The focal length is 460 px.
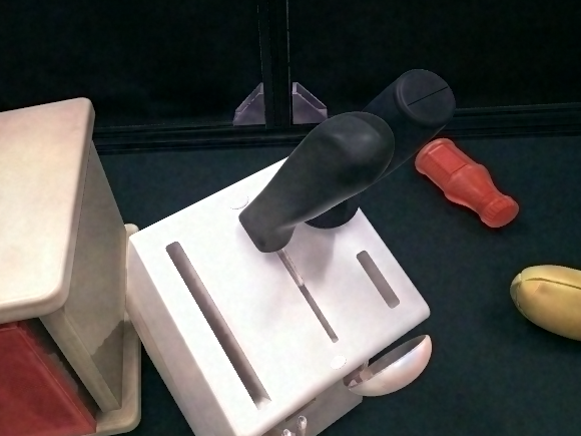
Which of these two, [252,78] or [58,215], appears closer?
[58,215]

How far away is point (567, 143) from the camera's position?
38.8 centimetres

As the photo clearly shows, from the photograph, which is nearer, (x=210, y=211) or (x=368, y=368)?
(x=210, y=211)

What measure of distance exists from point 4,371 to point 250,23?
295 mm

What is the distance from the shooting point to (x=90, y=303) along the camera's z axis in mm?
200

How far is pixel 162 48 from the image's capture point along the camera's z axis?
0.369 m

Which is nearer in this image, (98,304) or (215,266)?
(215,266)

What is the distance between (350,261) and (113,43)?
1.032 ft

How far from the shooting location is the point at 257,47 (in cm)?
37.0

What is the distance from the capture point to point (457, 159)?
332 mm

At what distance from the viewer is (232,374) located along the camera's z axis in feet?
0.399

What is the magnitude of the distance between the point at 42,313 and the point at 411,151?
0.128 metres

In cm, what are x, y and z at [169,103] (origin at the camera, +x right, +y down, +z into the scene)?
(-10.8, -10.1, 40.3)

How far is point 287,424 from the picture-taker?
18.4 cm

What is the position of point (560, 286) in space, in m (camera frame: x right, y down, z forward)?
(0.123, 0.032, 0.237)

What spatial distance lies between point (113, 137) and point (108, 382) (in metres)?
0.254

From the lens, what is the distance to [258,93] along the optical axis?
374 millimetres
